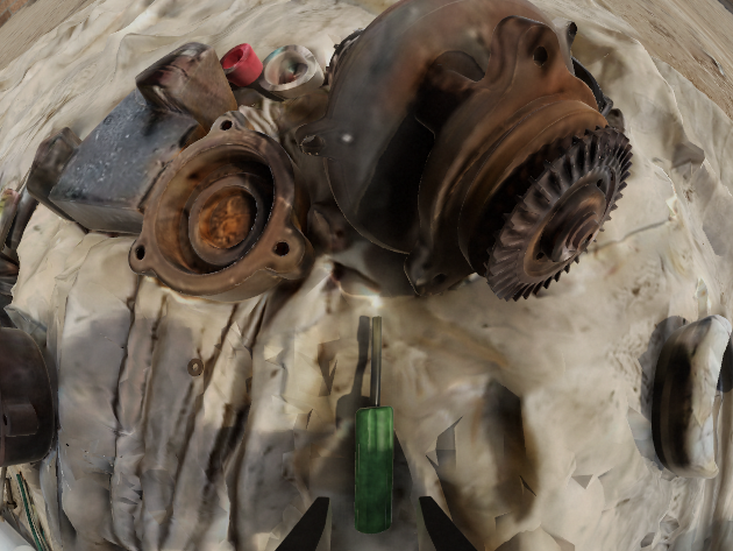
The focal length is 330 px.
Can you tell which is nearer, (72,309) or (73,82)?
(72,309)

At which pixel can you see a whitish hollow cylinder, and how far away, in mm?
[285,77], 201 mm

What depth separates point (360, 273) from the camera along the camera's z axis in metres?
0.147

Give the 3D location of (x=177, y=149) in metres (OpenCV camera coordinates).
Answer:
(-0.099, -0.066, 0.145)

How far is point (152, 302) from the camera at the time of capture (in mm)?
153

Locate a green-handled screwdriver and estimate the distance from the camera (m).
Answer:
(378,520), 0.099 m

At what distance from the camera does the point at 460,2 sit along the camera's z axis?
6.7cm

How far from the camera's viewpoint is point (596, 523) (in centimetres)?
9.2

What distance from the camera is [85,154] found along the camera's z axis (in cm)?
13.7

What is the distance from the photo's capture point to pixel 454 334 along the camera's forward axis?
0.135 m

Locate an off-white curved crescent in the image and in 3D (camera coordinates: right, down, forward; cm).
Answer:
(681, 440), at (14.3, 7.6, 8.8)

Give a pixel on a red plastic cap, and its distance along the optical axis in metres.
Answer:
(243, 64), 0.170 metres

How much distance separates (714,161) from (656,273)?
18.8cm

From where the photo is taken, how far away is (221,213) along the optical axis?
16.1cm

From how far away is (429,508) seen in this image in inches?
3.21

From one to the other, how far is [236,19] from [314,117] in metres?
0.202

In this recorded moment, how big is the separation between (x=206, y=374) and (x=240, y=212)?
8.3cm

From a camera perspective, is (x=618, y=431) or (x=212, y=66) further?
(x=212, y=66)

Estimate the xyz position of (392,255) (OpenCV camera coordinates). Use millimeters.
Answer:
(12, -9, 150)

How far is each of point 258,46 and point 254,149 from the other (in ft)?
0.478

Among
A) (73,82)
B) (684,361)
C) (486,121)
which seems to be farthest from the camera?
(73,82)
